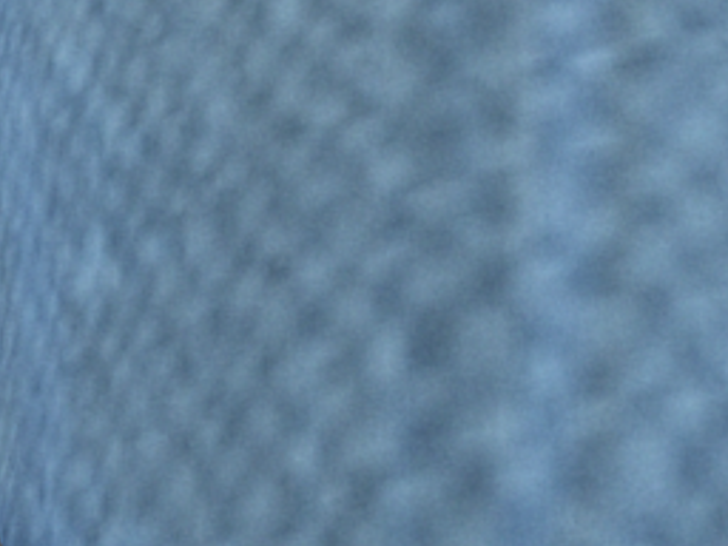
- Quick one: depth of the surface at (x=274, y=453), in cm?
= 4.1
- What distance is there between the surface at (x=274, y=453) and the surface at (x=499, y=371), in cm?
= 0.6
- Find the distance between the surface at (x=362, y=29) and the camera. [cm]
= 4.5
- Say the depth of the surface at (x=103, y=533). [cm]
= 4.5
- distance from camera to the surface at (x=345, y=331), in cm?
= 4.1
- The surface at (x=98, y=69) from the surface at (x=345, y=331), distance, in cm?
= 1.7
